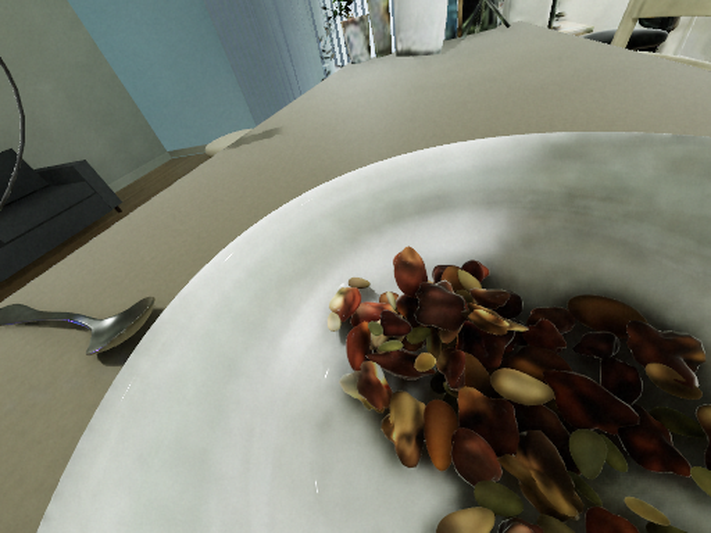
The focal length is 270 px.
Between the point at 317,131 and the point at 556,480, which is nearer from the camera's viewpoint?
the point at 556,480

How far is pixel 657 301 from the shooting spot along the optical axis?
8.5 centimetres

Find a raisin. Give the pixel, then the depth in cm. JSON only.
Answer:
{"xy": [578, 396], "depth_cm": 7.8}

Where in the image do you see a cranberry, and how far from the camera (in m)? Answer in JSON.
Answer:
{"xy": [361, 312], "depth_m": 0.106}

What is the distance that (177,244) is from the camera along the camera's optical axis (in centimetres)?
25.0

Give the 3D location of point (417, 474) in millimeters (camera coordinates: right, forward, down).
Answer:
(18, 80, 61)

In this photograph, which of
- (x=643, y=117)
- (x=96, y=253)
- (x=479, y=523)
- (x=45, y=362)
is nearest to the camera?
(x=479, y=523)

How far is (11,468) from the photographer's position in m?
0.123

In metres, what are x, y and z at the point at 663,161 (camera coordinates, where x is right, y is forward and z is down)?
(0.088, 0.078, -0.030)

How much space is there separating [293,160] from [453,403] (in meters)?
0.346

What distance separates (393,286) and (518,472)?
7.2 cm

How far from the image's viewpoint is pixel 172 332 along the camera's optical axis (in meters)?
0.065

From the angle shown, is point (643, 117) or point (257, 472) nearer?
point (257, 472)

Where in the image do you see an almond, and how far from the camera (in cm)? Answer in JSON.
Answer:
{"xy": [531, 361], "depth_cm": 9.0}

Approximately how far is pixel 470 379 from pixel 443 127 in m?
0.324

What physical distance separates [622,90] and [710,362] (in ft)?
1.181

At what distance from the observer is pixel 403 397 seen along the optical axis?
0.086m

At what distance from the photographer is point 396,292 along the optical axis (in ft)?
0.396

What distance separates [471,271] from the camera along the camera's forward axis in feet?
0.360

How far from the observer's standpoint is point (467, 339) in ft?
0.313
